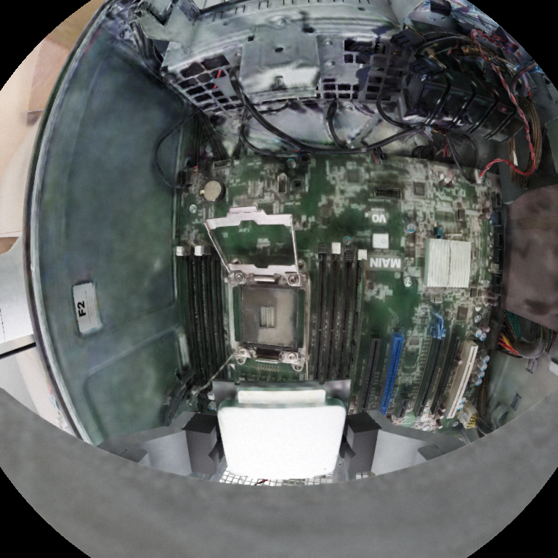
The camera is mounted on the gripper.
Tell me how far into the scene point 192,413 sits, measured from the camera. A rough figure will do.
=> 7 cm
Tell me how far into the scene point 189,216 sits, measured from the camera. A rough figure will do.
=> 21 cm
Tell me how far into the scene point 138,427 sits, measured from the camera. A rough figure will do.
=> 15 cm
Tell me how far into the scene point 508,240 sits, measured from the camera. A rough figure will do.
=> 12 cm
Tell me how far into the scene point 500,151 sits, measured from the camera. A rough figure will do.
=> 13 cm
